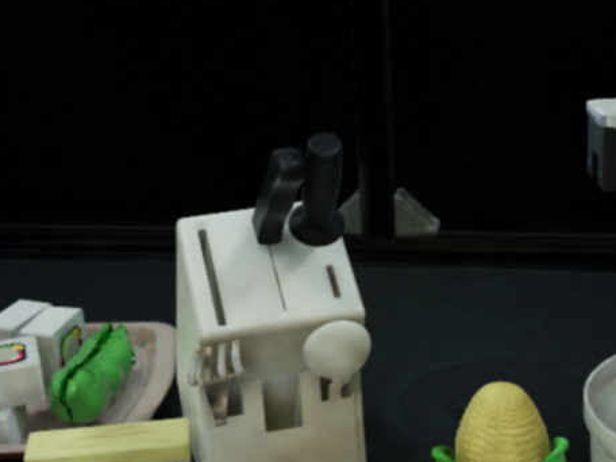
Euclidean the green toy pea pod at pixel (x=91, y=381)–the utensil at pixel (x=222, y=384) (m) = 0.128
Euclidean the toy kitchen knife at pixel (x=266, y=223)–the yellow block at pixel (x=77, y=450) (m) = 0.140
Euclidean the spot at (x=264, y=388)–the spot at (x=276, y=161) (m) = 0.109
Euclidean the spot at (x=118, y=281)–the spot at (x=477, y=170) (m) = 0.247
